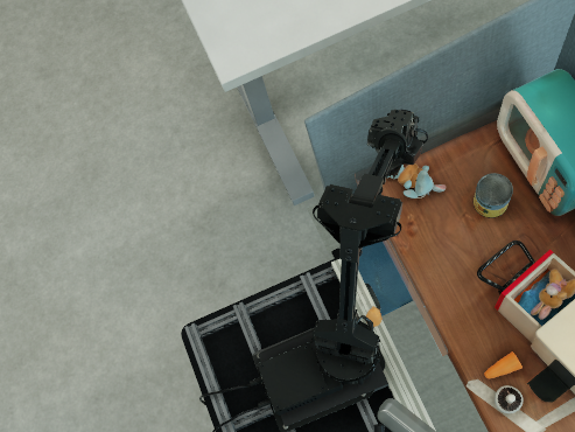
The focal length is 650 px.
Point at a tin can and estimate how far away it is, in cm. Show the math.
Location: (498, 189)
Edge pixels: (484, 216), (500, 174)
Apparent size = √((500 − 484)² + (216 − 174)²) = 45 px
Real size ≈ 8.2 cm
Distance = focal length × real size / apparent size = 650 × 8.2 / 45 = 118.4 cm
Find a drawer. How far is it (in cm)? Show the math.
Location: (552, 263)
Edge pixels: (499, 311), (556, 255)
Apparent size = √((556 − 499)² + (311 − 255)²) = 80 px
Real size ≈ 13.6 cm
Distance = focal length × real size / apparent size = 650 × 13.6 / 80 = 110.5 cm
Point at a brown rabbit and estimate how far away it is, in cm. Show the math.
Location: (548, 298)
Edge pixels: (545, 317), (564, 279)
Apparent size = √((564 − 545)² + (317 − 279)²) = 42 px
Real size ≈ 7.0 cm
Distance = focal length × real size / apparent size = 650 × 7.0 / 42 = 108.3 cm
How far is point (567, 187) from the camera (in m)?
1.088
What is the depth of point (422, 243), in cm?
121.4
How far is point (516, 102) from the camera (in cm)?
112.4
